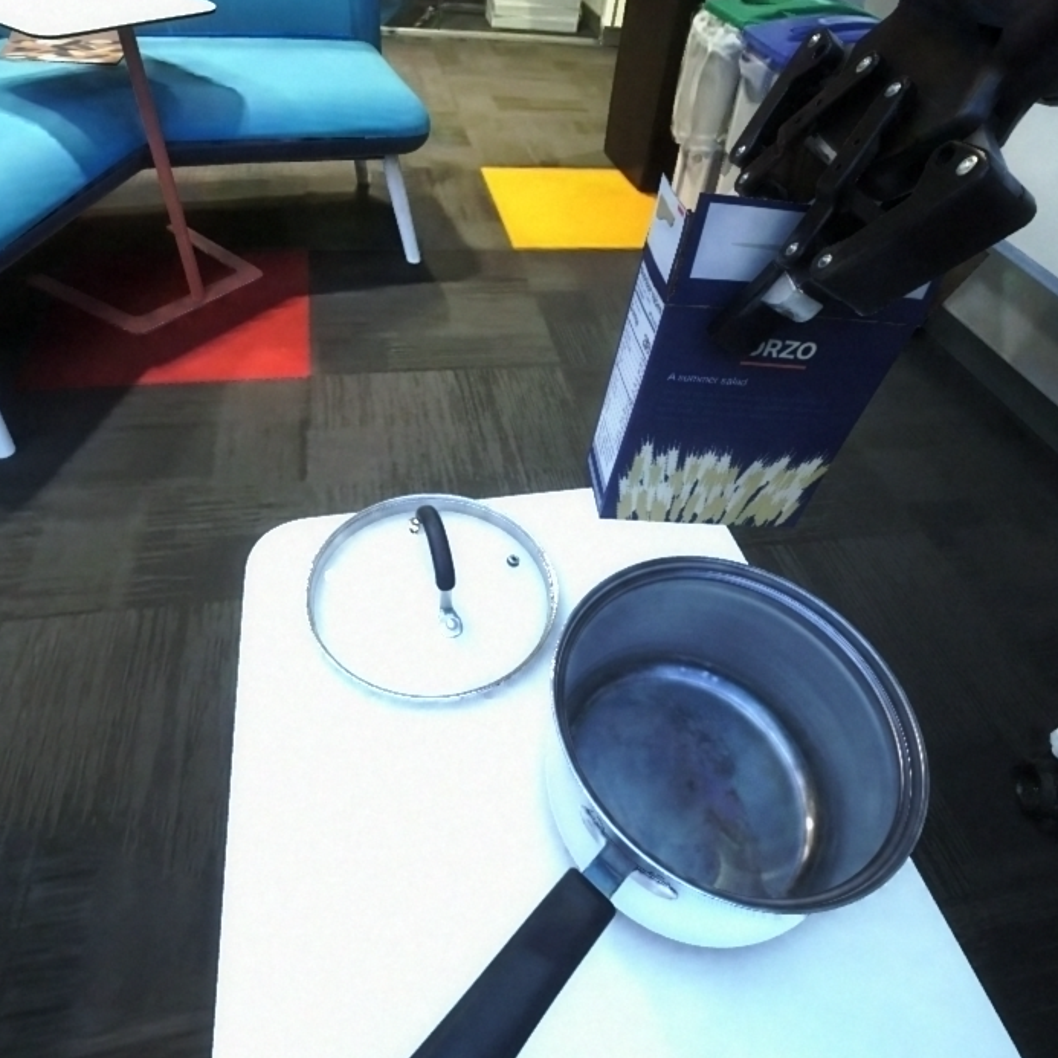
Is the width of the clear glass pot lid @ (382,576) above 3.9 inches? Format: JSON
Answer: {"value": true}
Taking depth into account, what's the distance between the saucepan @ (716,716) and the clear glass pot lid @ (382,576)? I need it in inches. Format: JSON
Answer: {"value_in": 8.8}
